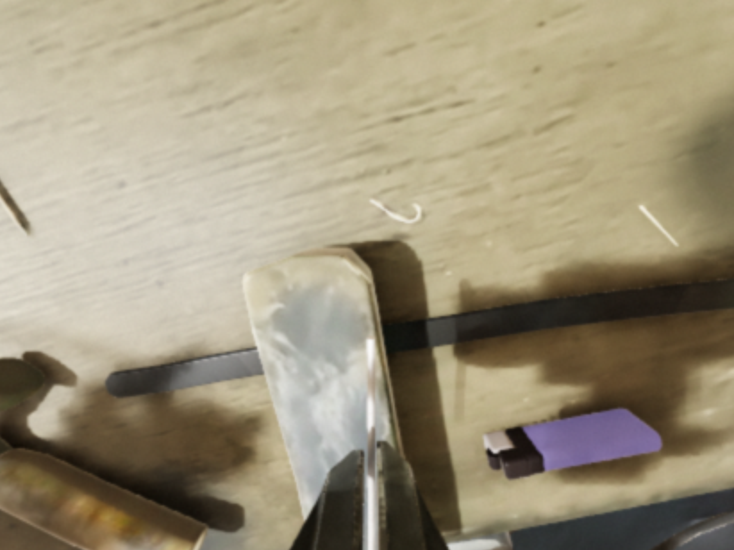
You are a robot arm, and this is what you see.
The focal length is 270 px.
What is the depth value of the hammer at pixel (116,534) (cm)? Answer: 14.2 centimetres
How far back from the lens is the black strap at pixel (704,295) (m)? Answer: 0.136 metres
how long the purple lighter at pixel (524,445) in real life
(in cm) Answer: 8.1 centimetres
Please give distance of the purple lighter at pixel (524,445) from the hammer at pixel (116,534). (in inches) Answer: 8.7 inches
